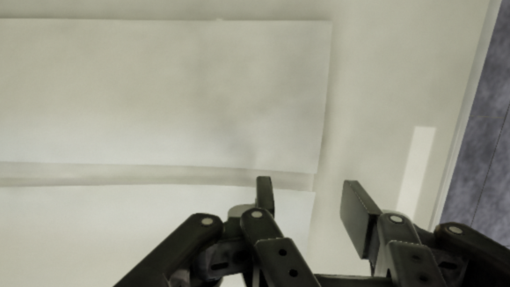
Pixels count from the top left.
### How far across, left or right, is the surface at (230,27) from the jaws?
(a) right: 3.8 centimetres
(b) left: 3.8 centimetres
b

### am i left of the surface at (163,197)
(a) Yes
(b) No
b

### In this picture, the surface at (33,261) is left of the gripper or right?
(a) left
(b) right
a

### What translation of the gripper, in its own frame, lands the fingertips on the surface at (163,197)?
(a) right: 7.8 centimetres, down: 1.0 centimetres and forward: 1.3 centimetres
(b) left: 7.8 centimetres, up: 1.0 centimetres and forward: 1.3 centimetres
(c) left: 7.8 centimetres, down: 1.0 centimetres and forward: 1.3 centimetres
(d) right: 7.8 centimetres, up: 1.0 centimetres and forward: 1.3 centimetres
c

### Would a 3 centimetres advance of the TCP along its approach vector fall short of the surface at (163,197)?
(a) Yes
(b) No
b

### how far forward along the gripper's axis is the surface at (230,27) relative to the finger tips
1.6 centimetres.

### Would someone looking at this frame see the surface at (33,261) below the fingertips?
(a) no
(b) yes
b

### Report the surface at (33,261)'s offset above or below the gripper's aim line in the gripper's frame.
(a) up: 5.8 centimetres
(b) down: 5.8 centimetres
b

